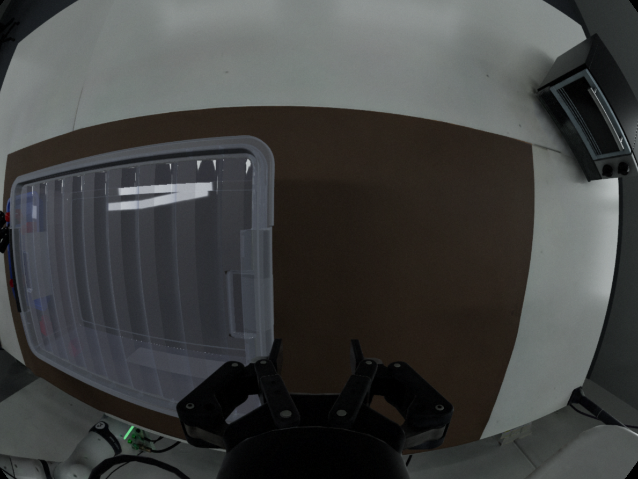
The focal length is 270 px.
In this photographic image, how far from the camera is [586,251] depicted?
1.592ft

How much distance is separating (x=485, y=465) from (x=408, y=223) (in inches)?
57.28

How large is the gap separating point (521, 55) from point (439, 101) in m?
0.350

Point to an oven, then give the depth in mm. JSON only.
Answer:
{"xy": [588, 110], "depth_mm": 330}

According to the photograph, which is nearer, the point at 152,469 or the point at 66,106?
the point at 66,106

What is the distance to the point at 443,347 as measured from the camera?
1.625ft

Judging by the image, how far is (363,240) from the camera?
18.73 inches

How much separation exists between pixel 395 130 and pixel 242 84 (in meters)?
0.307

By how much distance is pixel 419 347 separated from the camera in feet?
1.621

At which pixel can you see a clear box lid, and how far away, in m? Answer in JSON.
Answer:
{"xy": [170, 329], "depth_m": 0.311}

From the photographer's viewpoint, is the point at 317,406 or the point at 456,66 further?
the point at 456,66

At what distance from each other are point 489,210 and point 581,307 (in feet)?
1.592

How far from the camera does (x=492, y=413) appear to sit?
518mm

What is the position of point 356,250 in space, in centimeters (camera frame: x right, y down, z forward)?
(6.7, 2.0, 47.7)

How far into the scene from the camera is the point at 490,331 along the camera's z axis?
0.494 meters

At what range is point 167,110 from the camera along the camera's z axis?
1.489 feet

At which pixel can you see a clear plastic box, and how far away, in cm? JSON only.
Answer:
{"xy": [11, 244], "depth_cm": 29.4}

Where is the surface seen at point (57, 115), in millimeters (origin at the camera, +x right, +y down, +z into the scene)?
(-746, -352, 448)

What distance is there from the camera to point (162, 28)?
43.4 centimetres

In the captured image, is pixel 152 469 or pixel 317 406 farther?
pixel 152 469
